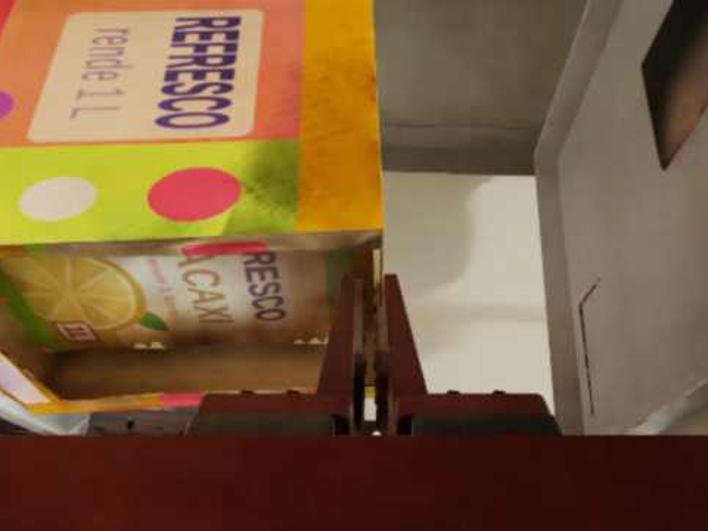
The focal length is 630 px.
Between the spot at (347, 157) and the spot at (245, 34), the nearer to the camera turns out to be the spot at (347, 157).
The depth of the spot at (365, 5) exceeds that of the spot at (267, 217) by 37 mm.
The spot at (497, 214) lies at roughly 730 mm from the camera.
